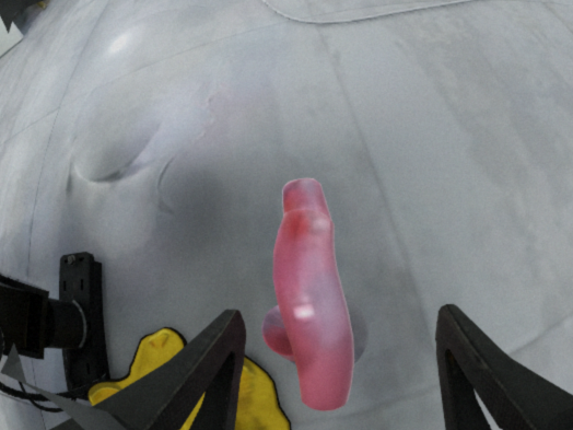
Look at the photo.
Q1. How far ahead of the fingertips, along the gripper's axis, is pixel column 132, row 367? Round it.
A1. About 6 centimeters

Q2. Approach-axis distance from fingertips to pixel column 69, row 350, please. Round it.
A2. About 4 centimeters

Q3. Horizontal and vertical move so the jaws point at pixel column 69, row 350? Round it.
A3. Left by 33 centimeters / down by 21 centimeters

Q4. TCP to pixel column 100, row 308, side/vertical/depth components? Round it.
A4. Left by 31 centimeters / down by 19 centimeters / forward by 11 centimeters

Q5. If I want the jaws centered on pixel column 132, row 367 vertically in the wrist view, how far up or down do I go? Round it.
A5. Down by 22 centimeters

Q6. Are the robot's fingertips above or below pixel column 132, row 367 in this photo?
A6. Above

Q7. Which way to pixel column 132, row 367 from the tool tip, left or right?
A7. Left

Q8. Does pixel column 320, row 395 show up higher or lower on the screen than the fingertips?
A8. Lower

